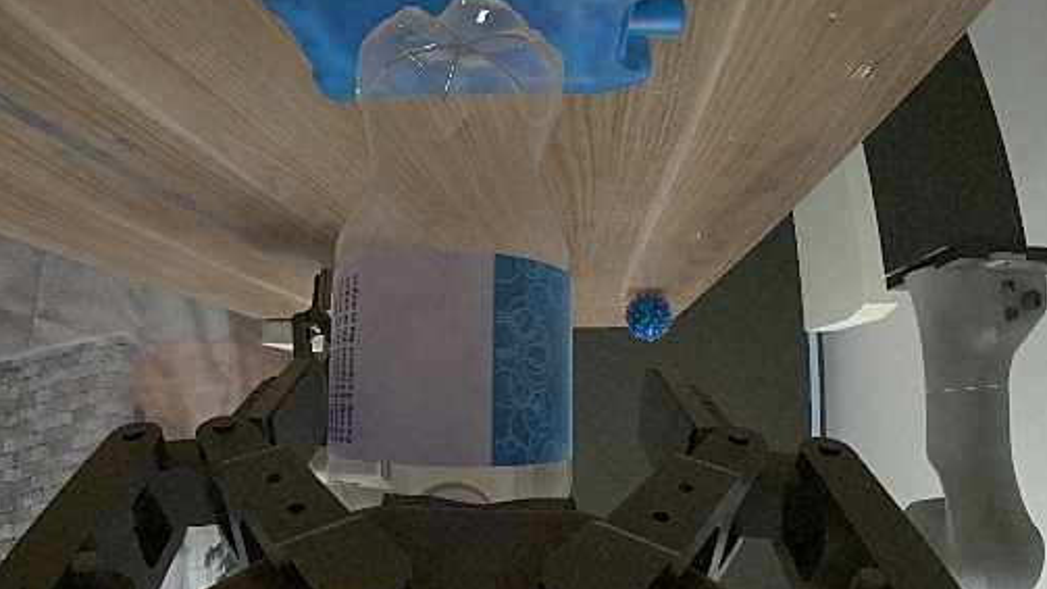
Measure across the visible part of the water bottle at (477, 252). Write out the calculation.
Actual size ≈ 6.3 cm
Endpoints: (335, 252), (572, 252)
Size in the image = 572 − 335 = 237 px
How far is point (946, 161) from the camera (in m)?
0.494
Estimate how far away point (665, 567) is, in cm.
6.0
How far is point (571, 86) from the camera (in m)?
0.214
